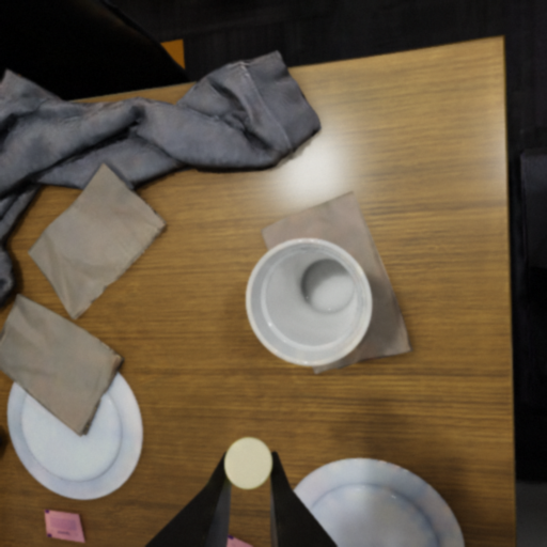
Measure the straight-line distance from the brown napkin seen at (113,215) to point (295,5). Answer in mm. 999 mm
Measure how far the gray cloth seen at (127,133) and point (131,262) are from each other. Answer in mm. 143 mm
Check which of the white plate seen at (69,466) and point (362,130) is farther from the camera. The white plate seen at (69,466)
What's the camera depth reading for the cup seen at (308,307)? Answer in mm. 431 mm
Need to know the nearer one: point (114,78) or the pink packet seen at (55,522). The pink packet seen at (55,522)
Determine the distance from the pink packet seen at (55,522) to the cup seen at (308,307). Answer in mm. 431 mm
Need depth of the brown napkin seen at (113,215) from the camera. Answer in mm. 497 mm
